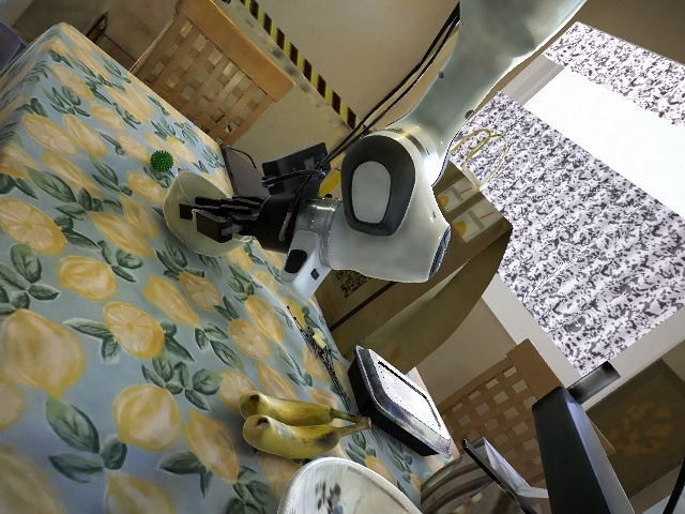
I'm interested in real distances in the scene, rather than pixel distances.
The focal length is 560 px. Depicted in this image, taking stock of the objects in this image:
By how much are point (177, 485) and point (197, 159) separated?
799 millimetres

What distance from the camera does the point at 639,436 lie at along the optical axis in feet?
5.85

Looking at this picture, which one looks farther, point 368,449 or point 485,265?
point 485,265

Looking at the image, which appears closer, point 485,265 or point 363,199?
point 363,199

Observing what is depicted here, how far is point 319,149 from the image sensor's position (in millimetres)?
714

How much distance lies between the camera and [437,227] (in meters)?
0.63

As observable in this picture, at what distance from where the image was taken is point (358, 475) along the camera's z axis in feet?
1.99

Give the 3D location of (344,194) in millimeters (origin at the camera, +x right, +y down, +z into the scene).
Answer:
(2, -71, 631)

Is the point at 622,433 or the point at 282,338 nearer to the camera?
the point at 282,338

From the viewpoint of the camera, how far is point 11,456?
1.271ft

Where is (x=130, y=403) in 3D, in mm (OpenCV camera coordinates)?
(-195, 134, 513)

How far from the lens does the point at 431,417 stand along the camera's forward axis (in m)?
0.97

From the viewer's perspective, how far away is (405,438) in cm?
91.3

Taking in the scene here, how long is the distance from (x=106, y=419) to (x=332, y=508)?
246 millimetres

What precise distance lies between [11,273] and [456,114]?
0.50 m

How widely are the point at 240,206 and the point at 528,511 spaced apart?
0.56m

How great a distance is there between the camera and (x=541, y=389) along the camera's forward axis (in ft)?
5.46
